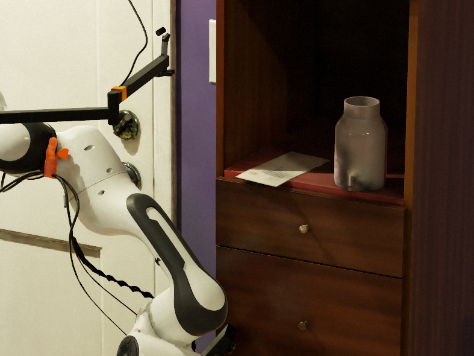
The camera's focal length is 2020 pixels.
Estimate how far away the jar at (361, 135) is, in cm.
340.2
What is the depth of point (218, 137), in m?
3.460
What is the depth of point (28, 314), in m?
4.269
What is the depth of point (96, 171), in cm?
339.8
